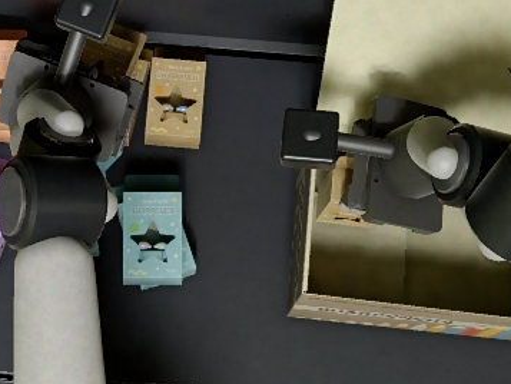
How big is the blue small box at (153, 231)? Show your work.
Real size ≈ 10.3 cm
Endpoints: (153, 174), (153, 285)
Size in pixels = 285 - 174 = 111 px
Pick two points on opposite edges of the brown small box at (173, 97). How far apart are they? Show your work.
Real size ≈ 5.1 cm
Endpoints: (149, 95), (203, 100)
Size in pixels = √((203 - 149)² + (100 - 95)²) = 54 px
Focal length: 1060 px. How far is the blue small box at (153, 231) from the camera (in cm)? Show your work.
Depth = focal length × real size / size in pixels = 1060 × 10.3 / 111 = 98.4 cm
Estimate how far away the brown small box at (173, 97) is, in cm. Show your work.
Depth = focal length × real size / size in pixels = 1060 × 5.1 / 54 = 100.1 cm
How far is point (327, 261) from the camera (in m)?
0.976
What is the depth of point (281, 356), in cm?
95.5
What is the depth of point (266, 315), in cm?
96.5
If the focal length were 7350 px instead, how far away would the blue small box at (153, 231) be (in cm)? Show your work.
Depth = focal length × real size / size in pixels = 7350 × 10.3 / 111 = 682.0 cm
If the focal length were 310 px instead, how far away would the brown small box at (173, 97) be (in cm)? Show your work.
Depth = focal length × real size / size in pixels = 310 × 5.1 / 54 = 29.3 cm
